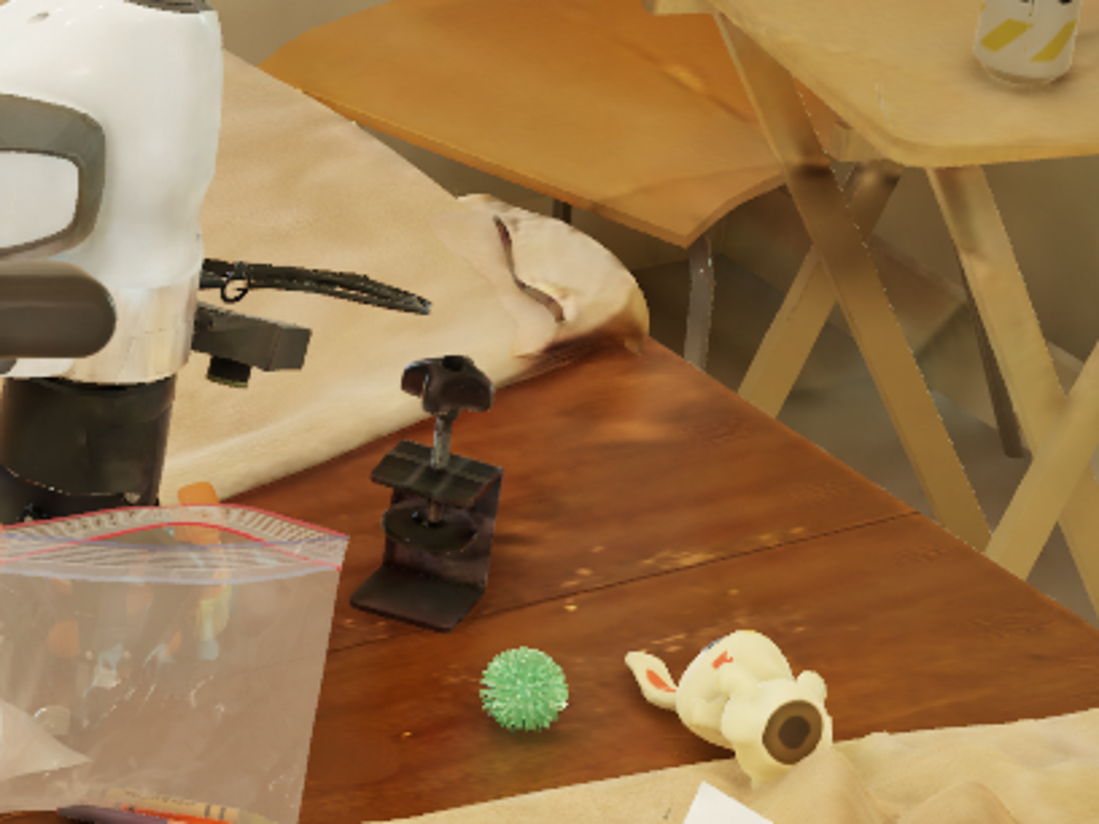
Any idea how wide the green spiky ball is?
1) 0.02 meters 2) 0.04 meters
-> 2
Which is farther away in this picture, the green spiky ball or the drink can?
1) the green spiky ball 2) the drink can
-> 2
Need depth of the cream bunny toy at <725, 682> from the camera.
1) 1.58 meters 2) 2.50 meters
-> 2
